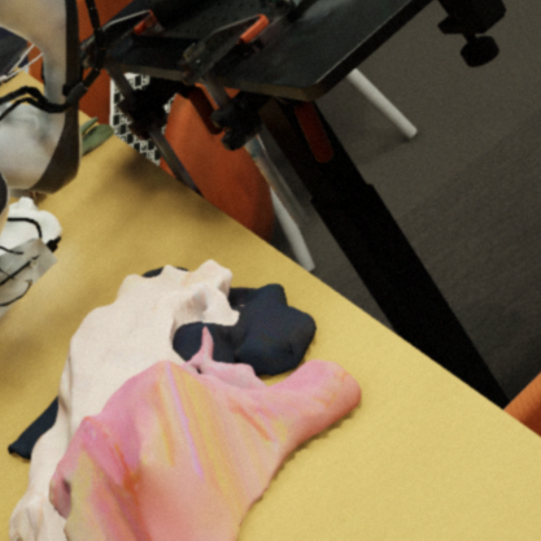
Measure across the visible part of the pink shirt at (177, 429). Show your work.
Actual size ≈ 16.3 cm
Edges: (125, 381), (256, 500)
Apparent size = √((256 − 125)² + (500 − 381)²) = 177 px
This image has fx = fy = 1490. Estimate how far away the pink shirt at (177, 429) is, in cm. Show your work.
Depth = focal length × actual size ÷ apparent size = 1490 × 16.3 ÷ 177 = 137.2 cm
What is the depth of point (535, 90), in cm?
312.1
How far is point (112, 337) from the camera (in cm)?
149.4
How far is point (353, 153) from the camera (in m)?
3.390
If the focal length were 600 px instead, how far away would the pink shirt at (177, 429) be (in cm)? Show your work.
Depth = focal length × actual size ÷ apparent size = 600 × 16.3 ÷ 177 = 55.3 cm
